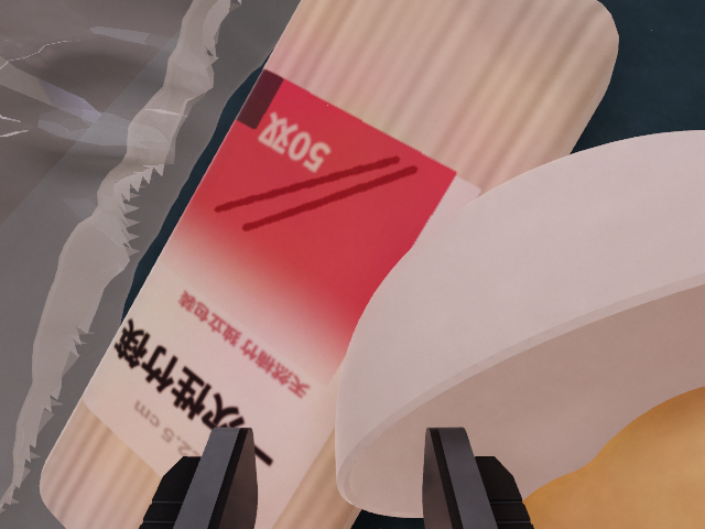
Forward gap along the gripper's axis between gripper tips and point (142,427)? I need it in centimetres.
Still 6.5 centimetres.

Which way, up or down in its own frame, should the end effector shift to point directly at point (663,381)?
Move down.

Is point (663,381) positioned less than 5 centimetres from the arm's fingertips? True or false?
false

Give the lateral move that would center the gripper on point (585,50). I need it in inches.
Roughly 2.5 inches right for point (585,50).

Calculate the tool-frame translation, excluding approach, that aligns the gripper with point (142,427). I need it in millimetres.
It's 64 millimetres left and 37 millimetres down.

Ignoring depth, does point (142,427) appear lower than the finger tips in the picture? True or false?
False.

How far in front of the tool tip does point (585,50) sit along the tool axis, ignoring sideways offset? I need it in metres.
0.072 metres forward.

